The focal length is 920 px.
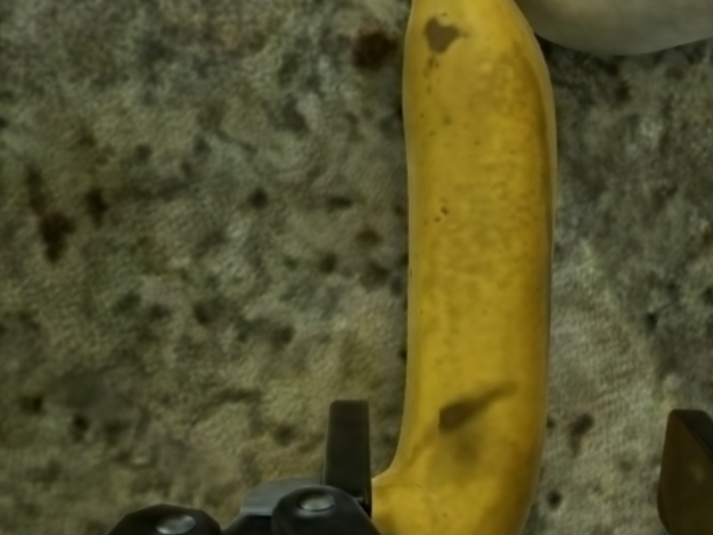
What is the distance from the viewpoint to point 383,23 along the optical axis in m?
0.23

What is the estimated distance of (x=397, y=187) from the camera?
23.7 centimetres

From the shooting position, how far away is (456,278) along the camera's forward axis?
0.21 metres

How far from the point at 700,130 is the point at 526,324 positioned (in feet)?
0.33

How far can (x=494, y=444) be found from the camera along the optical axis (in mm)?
211

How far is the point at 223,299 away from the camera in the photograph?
0.22m

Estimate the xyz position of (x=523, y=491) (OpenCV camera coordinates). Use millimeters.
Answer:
(39, 53, 216)

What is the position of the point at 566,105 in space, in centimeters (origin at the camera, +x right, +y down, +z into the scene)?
(5.7, -4.4, 25.4)

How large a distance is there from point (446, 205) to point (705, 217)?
101 millimetres

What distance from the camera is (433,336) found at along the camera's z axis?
8.41 inches

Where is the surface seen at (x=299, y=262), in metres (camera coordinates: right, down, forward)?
(-0.014, -0.001, 0.229)

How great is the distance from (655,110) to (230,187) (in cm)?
12.5

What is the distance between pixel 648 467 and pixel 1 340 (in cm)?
18.2

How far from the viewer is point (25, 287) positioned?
8.13 inches

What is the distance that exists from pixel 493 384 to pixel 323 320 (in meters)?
0.05

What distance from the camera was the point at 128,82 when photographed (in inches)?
8.38

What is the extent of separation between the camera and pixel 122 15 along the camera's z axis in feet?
0.69

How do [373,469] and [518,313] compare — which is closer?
[518,313]

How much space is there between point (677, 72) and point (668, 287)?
61 millimetres
